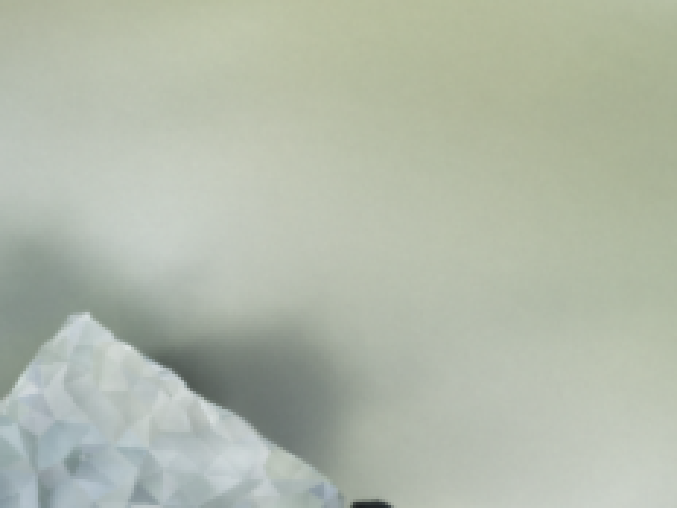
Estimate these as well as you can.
(1) What is the depth value of point <129, 442>, in cm?
Solution: 9.1 centimetres
(2) Point <77, 378> — depth, in cm?
Solution: 8.9 centimetres
(3) Point <220, 430> — depth, in cm?
Solution: 9.5 centimetres
(4) Along the viewing direction, how far away is point <150, 445>, in cm?
Solution: 9.2 centimetres
(5) What's the z-distance of point <16, 468> from the camera, in cm?
Solution: 8.9 centimetres
